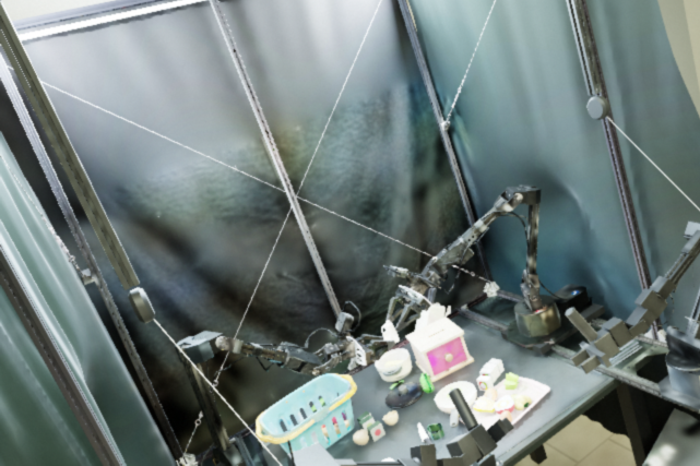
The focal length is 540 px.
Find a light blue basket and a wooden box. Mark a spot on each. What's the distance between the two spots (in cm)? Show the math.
Light blue basket: pixel (286, 408), depth ~ 153.7 cm
Wooden box: pixel (430, 354), depth ~ 161.2 cm
Difference in the image plane ~ 43.7 cm
Depth difference = 161.2 - 153.7 = 7.5 cm
Distance = sqrt(difference in the image plane**2 + depth difference**2) = sqrt(43.7**2 + 7.5**2) = 44.3 cm
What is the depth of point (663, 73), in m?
1.172
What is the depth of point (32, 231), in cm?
116.3
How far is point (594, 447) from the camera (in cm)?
221.0
